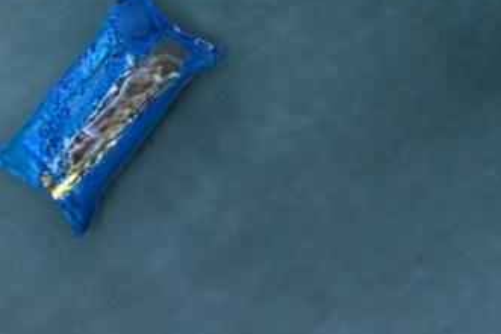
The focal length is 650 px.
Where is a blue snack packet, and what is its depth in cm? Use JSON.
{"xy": [99, 98], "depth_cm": 30.3}
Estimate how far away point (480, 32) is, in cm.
32.7
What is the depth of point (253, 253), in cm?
32.6
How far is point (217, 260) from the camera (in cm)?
32.8
